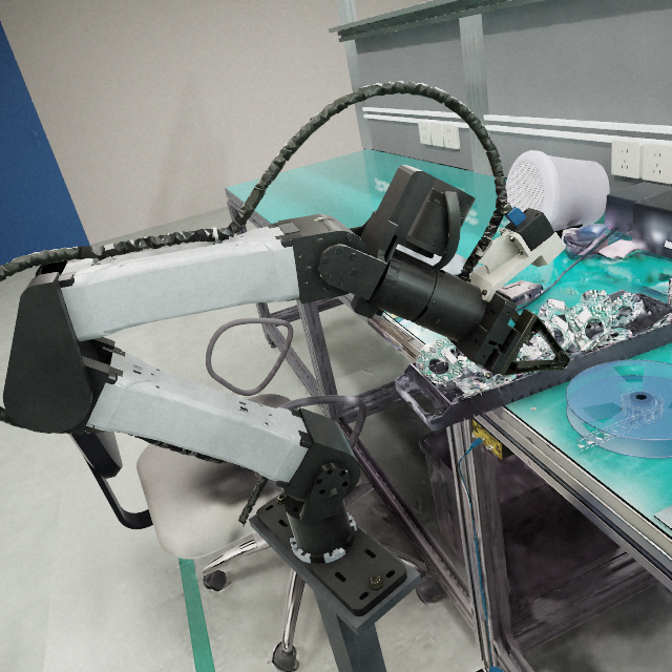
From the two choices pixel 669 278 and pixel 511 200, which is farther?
pixel 511 200

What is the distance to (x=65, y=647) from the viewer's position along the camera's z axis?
1.634 m

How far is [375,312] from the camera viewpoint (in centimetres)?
54.5

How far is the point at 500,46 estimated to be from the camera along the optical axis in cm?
171.3

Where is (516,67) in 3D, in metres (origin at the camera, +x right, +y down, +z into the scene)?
(0.512, -0.763, 1.679)

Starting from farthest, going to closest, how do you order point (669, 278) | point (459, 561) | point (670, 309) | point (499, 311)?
point (459, 561)
point (669, 278)
point (670, 309)
point (499, 311)

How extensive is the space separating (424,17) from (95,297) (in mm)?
1878

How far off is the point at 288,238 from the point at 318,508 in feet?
0.884

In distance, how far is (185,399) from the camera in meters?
0.519

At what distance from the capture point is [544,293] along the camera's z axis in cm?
110.8

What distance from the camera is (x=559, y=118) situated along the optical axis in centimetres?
158.4

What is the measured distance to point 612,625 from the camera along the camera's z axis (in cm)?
138.2

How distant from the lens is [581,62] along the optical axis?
4.757ft

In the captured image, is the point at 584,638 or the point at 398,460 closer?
the point at 584,638

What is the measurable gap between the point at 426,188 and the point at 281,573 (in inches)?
58.23

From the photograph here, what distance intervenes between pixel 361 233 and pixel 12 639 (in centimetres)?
177.2

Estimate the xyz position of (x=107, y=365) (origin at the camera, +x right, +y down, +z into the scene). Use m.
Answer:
(-0.189, 0.025, 0.487)

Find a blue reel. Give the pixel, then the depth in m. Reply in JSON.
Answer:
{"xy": [592, 390], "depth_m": 0.778}
